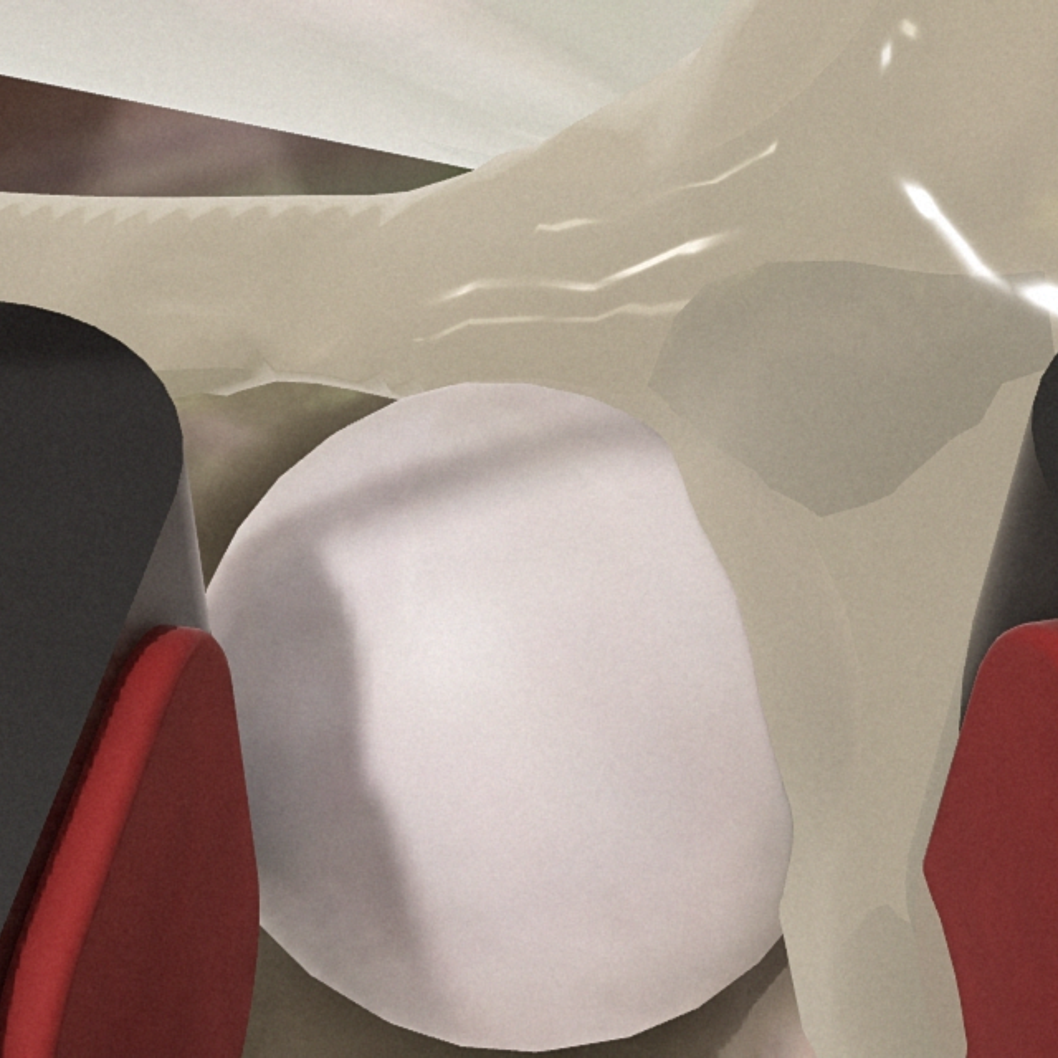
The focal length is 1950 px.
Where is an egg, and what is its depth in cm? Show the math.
Location: (531, 857)
Endpoints: (444, 386), (556, 1049)
Size in pixels = √((556 − 444)² + (1049 − 386)²) = 672 px
True size ≈ 4.2 cm
Depth = focal length × true size ÷ size in pixels = 1950 × 4.2 ÷ 672 = 12.2 cm
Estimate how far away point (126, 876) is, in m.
0.081
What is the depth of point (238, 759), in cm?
9.9
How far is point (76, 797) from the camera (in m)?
0.080
